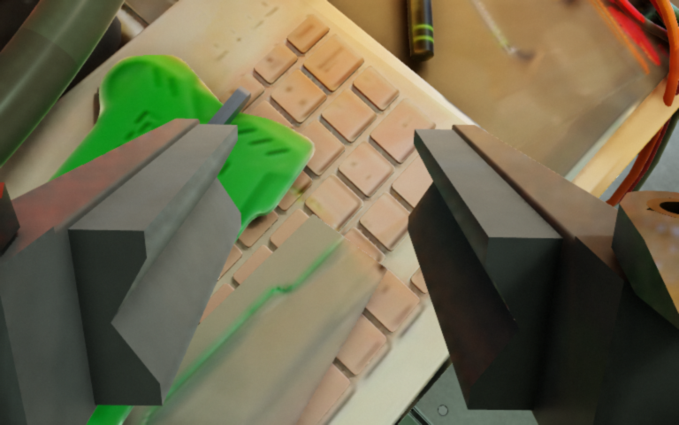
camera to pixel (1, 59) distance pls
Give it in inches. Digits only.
5.7

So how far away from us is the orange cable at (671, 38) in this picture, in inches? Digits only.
8.2

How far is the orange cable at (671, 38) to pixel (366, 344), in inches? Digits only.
6.4

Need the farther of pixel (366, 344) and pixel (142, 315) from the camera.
pixel (366, 344)

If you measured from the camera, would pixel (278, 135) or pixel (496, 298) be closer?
pixel (496, 298)

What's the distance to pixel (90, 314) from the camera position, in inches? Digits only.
2.3

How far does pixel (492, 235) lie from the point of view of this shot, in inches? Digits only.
2.2

